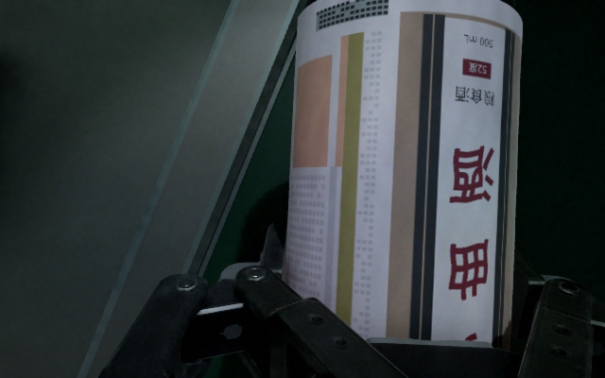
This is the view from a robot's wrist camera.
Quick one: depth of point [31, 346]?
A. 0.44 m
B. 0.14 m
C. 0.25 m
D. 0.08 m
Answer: C
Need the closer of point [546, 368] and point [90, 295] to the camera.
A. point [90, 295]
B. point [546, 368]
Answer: B
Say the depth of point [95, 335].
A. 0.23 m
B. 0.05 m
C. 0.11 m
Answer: A
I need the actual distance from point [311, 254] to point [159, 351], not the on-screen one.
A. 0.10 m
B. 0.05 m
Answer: B
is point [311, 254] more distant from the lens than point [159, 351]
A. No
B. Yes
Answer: B
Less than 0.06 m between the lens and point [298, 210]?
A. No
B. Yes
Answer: A
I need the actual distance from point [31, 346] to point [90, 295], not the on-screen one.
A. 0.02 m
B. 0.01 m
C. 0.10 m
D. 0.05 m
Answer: D
